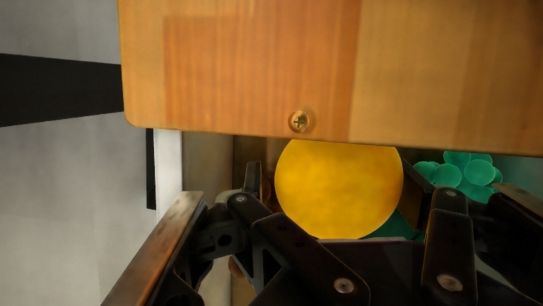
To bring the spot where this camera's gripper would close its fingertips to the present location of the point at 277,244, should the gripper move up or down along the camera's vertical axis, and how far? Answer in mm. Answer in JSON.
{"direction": "down", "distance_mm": 18}

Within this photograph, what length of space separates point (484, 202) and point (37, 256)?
1119 millimetres

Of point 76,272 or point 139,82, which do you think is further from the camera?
point 76,272

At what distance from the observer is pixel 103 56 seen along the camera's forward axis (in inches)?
28.47

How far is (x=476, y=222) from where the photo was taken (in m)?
0.115

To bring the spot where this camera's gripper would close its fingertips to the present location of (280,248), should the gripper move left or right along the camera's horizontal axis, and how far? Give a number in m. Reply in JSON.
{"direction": "left", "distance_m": 0.026}

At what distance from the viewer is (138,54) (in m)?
0.100

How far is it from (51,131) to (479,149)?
951mm

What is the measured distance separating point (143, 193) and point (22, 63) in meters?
0.472

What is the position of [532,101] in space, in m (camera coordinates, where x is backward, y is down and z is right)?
(-0.082, -0.014, 0.071)

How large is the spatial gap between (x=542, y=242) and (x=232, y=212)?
0.339 ft

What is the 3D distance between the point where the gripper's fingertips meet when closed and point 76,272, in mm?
982

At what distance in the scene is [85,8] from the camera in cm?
70.6

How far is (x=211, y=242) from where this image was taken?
0.114 metres

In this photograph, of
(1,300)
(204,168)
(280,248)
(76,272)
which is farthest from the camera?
(1,300)

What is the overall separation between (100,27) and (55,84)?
381 mm

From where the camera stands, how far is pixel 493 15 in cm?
8.0

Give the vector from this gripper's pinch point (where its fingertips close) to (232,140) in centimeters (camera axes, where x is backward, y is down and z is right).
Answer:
(-1.1, -1.6, -5.2)

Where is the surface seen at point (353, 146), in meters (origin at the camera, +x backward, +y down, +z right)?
(-0.129, -0.003, 0.035)

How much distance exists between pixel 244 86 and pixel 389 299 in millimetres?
72

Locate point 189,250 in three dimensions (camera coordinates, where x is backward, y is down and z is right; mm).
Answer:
(-113, 36, -30)

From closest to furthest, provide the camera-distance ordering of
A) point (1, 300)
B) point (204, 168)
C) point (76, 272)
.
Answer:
1. point (204, 168)
2. point (76, 272)
3. point (1, 300)

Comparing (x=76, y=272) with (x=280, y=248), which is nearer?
(x=280, y=248)

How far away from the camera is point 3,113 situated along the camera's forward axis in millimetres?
346

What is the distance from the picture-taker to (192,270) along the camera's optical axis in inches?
4.52

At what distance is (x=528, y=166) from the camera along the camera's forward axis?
0.151 meters
